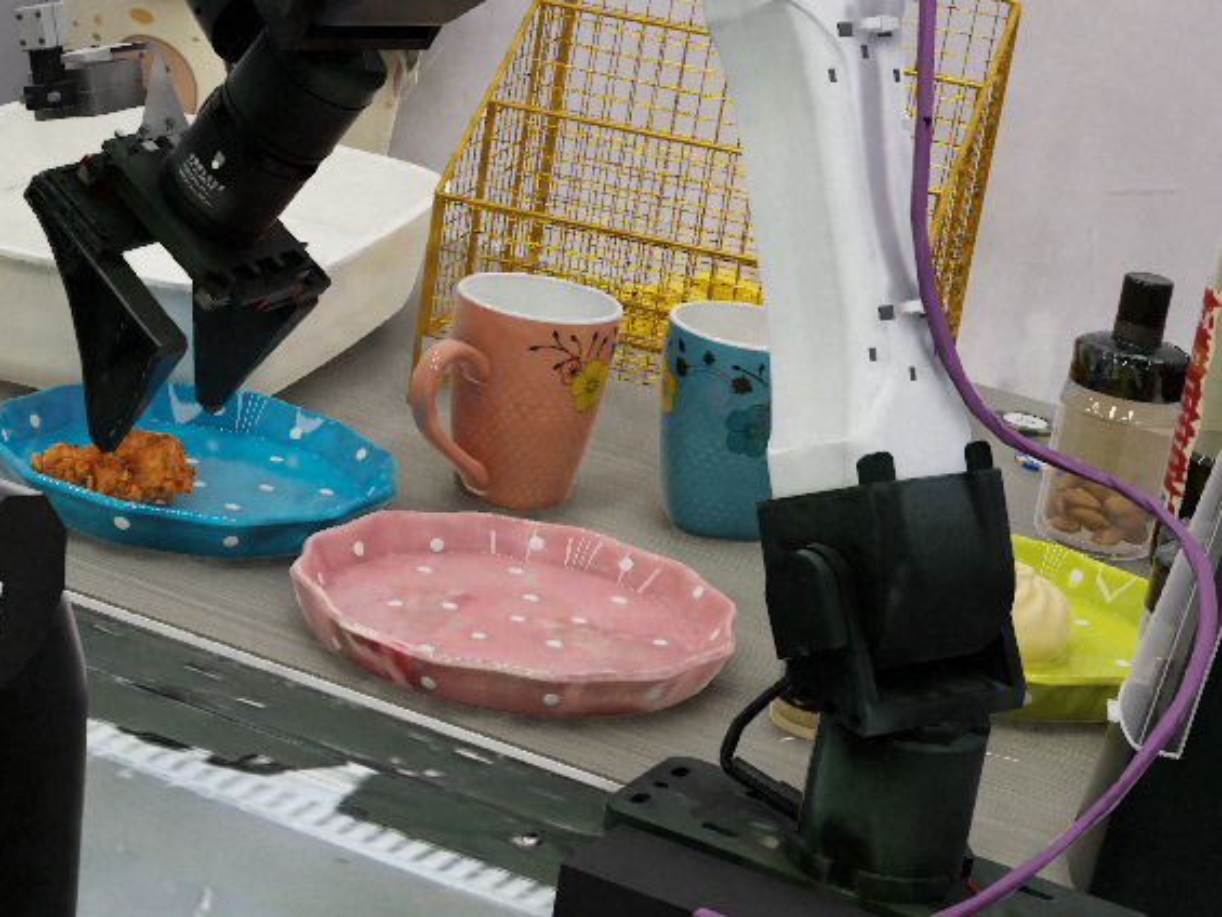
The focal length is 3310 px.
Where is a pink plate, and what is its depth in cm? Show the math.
Pixel: (658, 623)
Opposite edges: (292, 580), (734, 650)
Span in the image = √((734 - 292)² + (650 - 580)²) = 448 px
Real span ≈ 19.3 cm
Distance = focal length · real span / span in the image = 3310 · 19.3 / 448 = 142.6 cm
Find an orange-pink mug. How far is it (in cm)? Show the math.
Pixel: (524, 416)
Opposite edges: (471, 498), (545, 277)
Span in the image = √((545 - 471)² + (498 - 277)²) = 233 px
Real span ≈ 12.0 cm
Distance = focal length · real span / span in the image = 3310 · 12.0 / 233 = 170.5 cm
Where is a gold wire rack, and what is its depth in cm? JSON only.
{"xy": [431, 271], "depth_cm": 174.8}
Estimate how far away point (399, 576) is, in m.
1.499
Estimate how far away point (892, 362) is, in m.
1.189
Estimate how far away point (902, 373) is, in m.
1.191
